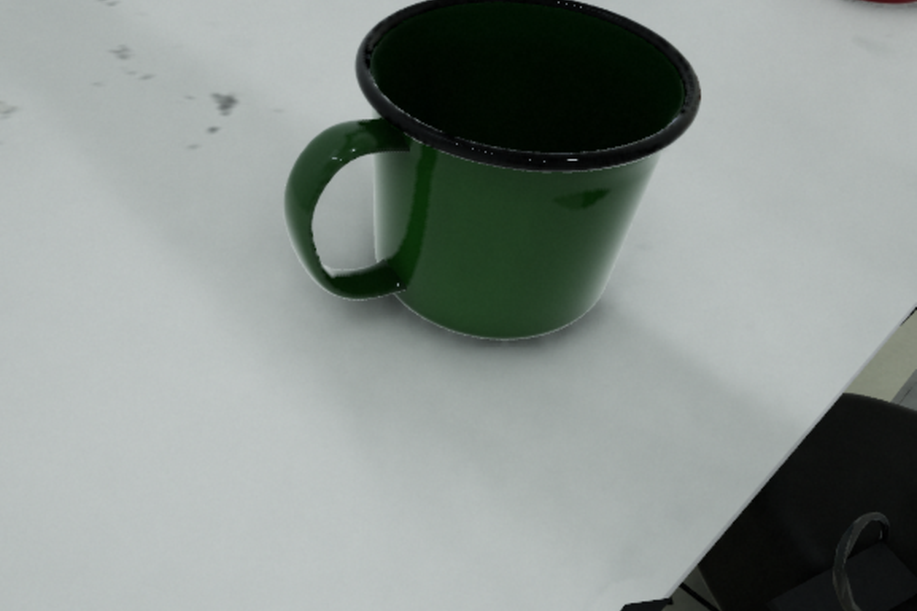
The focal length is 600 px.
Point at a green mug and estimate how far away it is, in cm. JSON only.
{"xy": [525, 220], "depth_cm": 16.0}
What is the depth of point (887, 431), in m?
0.588
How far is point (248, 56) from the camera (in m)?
0.321
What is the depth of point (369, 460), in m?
0.176
